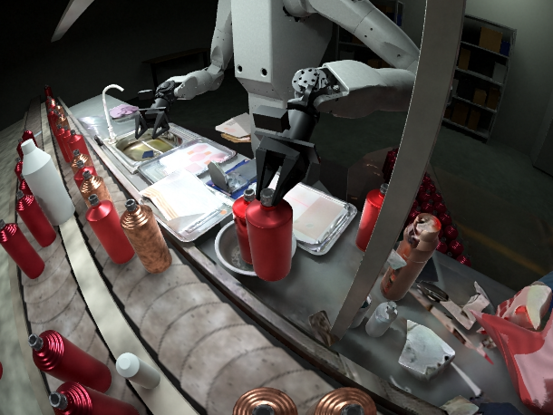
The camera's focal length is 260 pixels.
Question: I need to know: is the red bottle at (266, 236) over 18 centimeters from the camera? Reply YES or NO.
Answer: YES

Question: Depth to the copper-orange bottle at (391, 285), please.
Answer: About 55.4 centimeters

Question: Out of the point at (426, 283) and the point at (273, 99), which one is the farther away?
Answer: The point at (273, 99)

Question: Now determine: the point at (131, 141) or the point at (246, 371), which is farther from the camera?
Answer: The point at (131, 141)

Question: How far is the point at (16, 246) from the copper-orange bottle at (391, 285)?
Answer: About 97.8 centimeters

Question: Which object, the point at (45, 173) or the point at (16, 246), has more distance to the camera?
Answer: The point at (45, 173)

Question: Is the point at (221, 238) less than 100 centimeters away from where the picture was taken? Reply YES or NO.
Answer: YES

